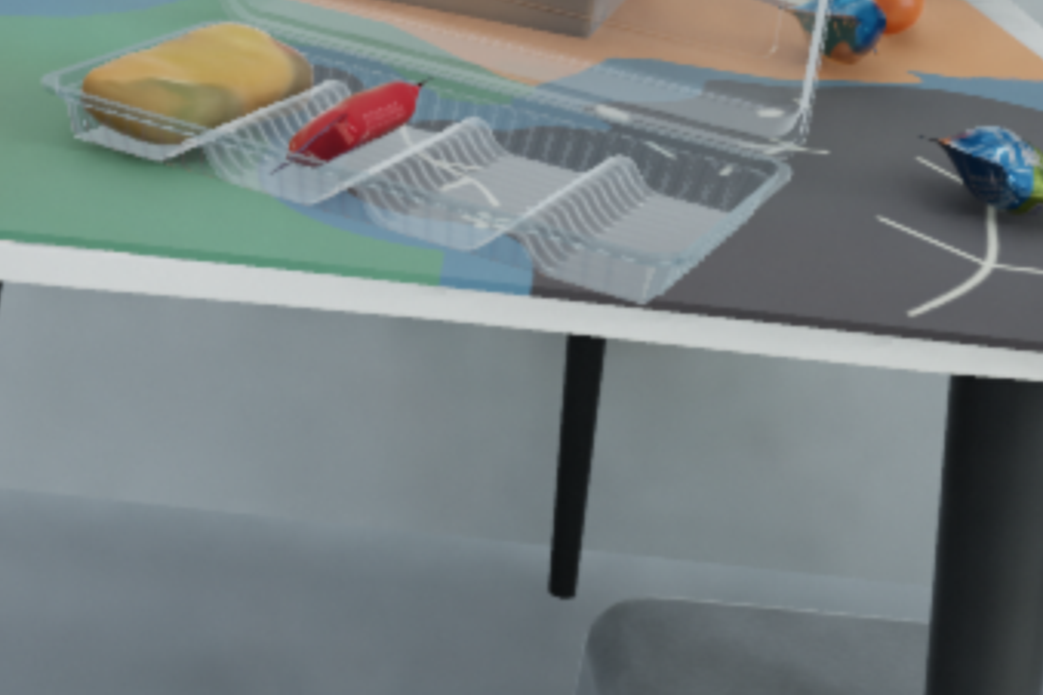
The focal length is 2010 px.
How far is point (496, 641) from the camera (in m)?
1.76
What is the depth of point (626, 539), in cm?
193.5
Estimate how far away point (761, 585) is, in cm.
191.1
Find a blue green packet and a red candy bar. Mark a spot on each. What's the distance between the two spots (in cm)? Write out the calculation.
Blue green packet: at (1019, 192), depth ~ 66.6 cm
Red candy bar: at (389, 109), depth ~ 64.5 cm
Gap in the image plane ~ 21.1 cm
Depth gap = 66.6 - 64.5 = 2.1 cm
Total distance = sqrt(gap in the image plane**2 + depth gap**2) = sqrt(21.1**2 + 2.1**2) = 21.2 cm
